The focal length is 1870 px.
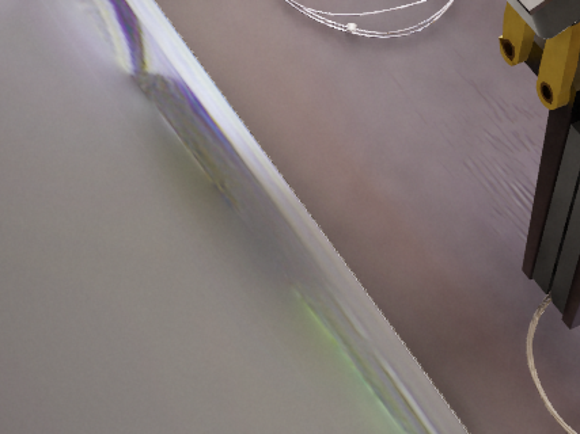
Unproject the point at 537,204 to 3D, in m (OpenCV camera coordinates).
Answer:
(0.071, -0.004, 0.538)

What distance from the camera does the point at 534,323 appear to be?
1.789 feet

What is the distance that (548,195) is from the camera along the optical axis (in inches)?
20.91

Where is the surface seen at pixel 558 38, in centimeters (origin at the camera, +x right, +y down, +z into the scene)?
(7.0, -4.6, 48.7)

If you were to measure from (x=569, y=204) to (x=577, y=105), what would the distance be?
0.110ft

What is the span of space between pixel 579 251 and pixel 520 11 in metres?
0.11

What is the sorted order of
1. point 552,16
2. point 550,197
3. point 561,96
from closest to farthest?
1. point 552,16
2. point 561,96
3. point 550,197

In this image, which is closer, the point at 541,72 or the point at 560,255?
the point at 541,72

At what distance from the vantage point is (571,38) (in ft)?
1.58

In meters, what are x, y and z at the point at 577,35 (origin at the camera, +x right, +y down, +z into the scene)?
(0.074, -0.047, 0.483)

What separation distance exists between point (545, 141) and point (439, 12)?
0.15 m

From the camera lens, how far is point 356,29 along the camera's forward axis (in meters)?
0.66

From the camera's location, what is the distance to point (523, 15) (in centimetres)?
43.8

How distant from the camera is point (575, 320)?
0.55 meters

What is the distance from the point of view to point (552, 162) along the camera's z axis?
522 mm

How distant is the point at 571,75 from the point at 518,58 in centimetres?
2.1

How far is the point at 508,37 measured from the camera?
0.51 m

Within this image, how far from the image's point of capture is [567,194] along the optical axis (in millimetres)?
523

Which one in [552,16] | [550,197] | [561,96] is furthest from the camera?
[550,197]

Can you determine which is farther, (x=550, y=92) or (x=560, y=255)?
(x=560, y=255)

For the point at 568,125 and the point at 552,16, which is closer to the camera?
the point at 552,16

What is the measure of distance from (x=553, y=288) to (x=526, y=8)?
0.479 feet
